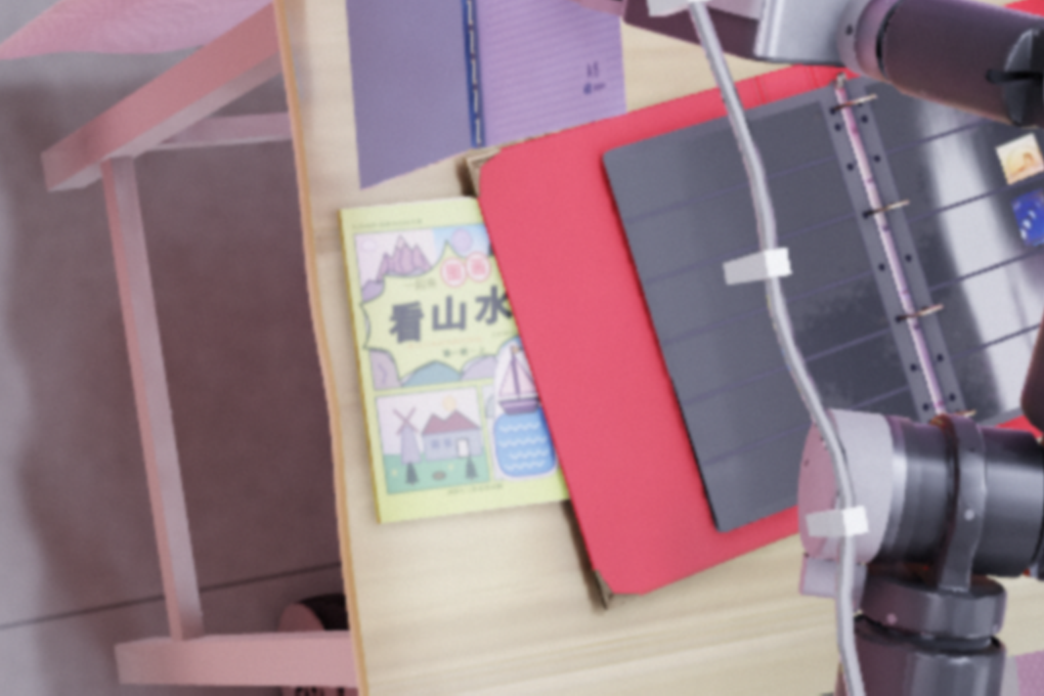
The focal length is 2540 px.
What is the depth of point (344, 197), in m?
1.692
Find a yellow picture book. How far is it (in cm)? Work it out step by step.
Pixel: (463, 420)
Edges: (433, 200), (473, 511)
Span in the image = √((473 − 433)² + (511 − 200)²) = 314 px
Real span ≈ 21.0 cm
Distance from the camera = focal length × real span ÷ span in the image = 2540 × 21.0 ÷ 314 = 169.9 cm
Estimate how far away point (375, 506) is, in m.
1.668
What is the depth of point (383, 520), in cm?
166.5
